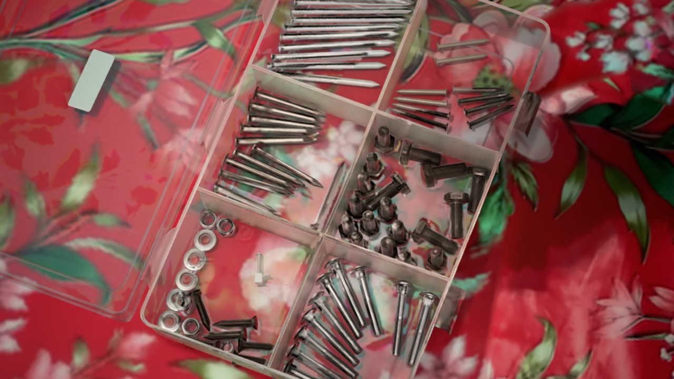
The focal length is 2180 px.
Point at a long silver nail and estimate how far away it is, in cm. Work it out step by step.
Location: (322, 36)
Edges: (279, 37), (394, 35)
Span in pixels = √((394 − 279)² + (37 − 35)²) = 115 px
Actual span ≈ 6.5 cm
Distance = focal length × actual span / span in pixels = 2180 × 6.5 / 115 = 123.2 cm
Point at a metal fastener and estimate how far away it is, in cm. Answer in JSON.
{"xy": [385, 207], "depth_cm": 117.3}
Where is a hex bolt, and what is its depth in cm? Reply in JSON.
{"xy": [390, 191], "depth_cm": 119.1}
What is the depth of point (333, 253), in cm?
118.6
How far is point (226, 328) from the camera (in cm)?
117.9
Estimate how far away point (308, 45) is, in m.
1.225
